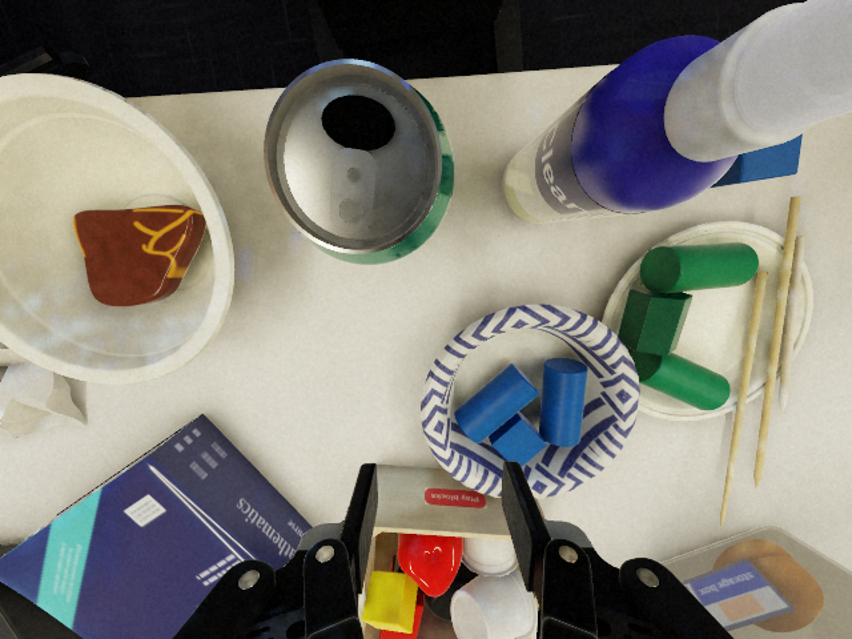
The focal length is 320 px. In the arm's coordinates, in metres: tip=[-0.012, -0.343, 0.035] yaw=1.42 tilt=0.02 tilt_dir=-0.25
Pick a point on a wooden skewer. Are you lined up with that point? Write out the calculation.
Wooden skewer: pixel (787, 244)
Going straight down, the gripper lands at: (434, 390)
Gap right in the image ≈ 0.227 m
Gap up in the image ≈ 0.094 m
Image right, in the arm's axes = (cos(yaw), sin(yaw)) = (cos(1.42), sin(1.42)) = (0.150, 0.989)
Image up, in the arm's axes = (-sin(yaw), cos(yaw)) = (-0.989, 0.150)
Move = gap right · image right + gap up · image up = 0.227 · (0.150, 0.989) + 0.094 · (-0.989, 0.150) = (-0.059, 0.239) m
New position = tip + move = (-0.012, -0.343) + (-0.059, 0.239) = (-0.071, -0.104) m
Distance to move = √((-0.059)² + 0.239²) = 0.246 m
Lined up (within 0.02 m)? 0.246 ≥ 0.02, so no
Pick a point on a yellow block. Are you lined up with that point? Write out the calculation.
Yellow block: pixel (398, 611)
Going straight down, the gripper lands at: (434, 390)
Gap right in the image ≈ -0.026 m
Gap up in the image ≈ -0.152 m
Image right, in the arm's axes = (cos(yaw), sin(yaw)) = (cos(1.42), sin(1.42)) = (0.150, 0.989)
Image up, in the arm's axes = (-sin(yaw), cos(yaw)) = (-0.989, 0.150)
Move = gap right · image right + gap up · image up = -0.026 · (0.150, 0.989) + (-0.152) · (-0.989, 0.150) = (0.146, -0.049) m
New position = tip + move = (-0.012, -0.343) + (0.146, -0.049) = (0.134, -0.392) m
Distance to move = √(0.146² + (-0.049)²) = 0.154 m
Lined up (within 0.02 m)? 0.154 ≥ 0.02, so no
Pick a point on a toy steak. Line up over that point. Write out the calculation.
Toy steak: pixel (137, 249)
Going straight down, the gripper lands at: (434, 390)
Gap right in the image ≈ -0.187 m
Gap up in the image ≈ 0.092 m
Image right, in the arm's axes = (cos(yaw), sin(yaw)) = (cos(1.42), sin(1.42)) = (0.150, 0.989)
Image up, in the arm's axes = (-sin(yaw), cos(yaw)) = (-0.989, 0.150)
Move = gap right · image right + gap up · image up = -0.187 · (0.150, 0.989) + 0.092 · (-0.989, 0.150) = (-0.119, -0.171) m
New position = tip + move = (-0.012, -0.343) + (-0.119, -0.171) = (-0.131, -0.514) m
Distance to move = √((-0.119)² + (-0.171)²) = 0.208 m
Lined up to begin with (within 0.02 m)? 0.208 ≥ 0.02, so no
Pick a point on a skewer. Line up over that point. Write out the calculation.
Skewer: pixel (743, 401)
Going straight down, the gripper lands at: (434, 390)
Gap right in the image ≈ 0.226 m
Gap up in the image ≈ -0.018 m
Image right, in the arm's axes = (cos(yaw), sin(yaw)) = (cos(1.42), sin(1.42)) = (0.150, 0.989)
Image up, in the arm's axes = (-sin(yaw), cos(yaw)) = (-0.989, 0.150)
Move = gap right · image right + gap up · image up = 0.226 · (0.150, 0.989) + (-0.018) · (-0.989, 0.150) = (0.052, 0.221) m
New position = tip + move = (-0.012, -0.343) + (0.052, 0.221) = (0.040, -0.122) m
Distance to move = √(0.052² + 0.221²) = 0.227 m
Lined up to begin with (within 0.02 m)? 0.227 ≥ 0.02, so no
